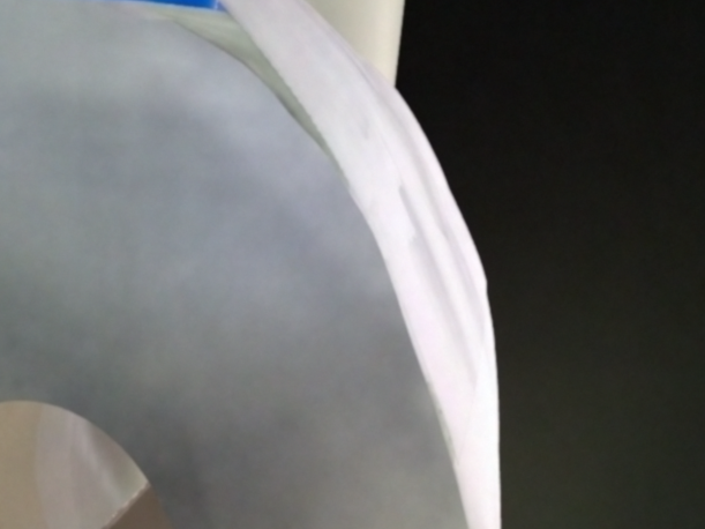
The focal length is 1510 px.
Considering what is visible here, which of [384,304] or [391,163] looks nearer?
[384,304]

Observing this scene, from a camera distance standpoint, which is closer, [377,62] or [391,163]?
[391,163]

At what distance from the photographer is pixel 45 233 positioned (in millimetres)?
134

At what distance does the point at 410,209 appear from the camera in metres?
0.16

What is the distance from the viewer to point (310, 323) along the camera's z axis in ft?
0.44

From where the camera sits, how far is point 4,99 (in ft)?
0.44

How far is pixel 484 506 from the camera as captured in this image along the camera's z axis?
15.2cm

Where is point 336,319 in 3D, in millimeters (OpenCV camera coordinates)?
(-1, 5, 133)

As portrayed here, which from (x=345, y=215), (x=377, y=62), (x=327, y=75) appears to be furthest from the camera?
(x=377, y=62)

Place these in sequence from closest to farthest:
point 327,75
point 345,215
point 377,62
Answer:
point 345,215, point 327,75, point 377,62

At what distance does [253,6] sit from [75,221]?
0.086 ft

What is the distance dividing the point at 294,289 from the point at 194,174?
0.043 ft

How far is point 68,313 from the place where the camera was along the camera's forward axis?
13.5cm

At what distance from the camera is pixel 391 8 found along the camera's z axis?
157.5 centimetres

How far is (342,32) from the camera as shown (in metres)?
1.22

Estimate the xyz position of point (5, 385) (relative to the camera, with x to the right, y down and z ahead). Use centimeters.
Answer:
(-3.1, 1.1, 13.7)

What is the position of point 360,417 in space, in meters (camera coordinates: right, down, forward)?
(0.001, 0.014, 0.134)

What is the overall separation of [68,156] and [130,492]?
0.11 m

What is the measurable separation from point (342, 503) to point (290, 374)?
0.01 meters

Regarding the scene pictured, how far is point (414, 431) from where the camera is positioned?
0.13 metres
